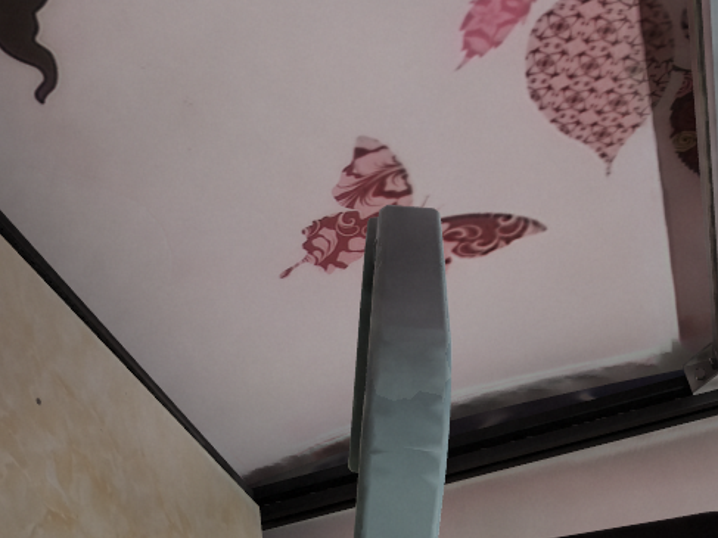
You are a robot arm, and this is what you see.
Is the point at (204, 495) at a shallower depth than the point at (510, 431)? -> Yes
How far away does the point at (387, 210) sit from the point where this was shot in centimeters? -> 17.6
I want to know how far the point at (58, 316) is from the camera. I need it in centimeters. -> 64.0
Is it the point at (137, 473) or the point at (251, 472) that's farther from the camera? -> point at (251, 472)
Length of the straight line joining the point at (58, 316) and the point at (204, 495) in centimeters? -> 21.4
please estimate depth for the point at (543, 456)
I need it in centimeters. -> 93.5
